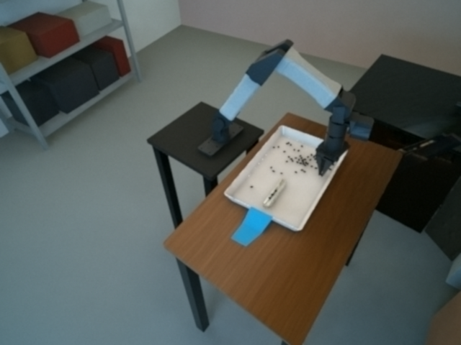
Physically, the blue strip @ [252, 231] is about 11 cm in length.
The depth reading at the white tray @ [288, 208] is 104 cm.
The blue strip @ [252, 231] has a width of 6 cm.
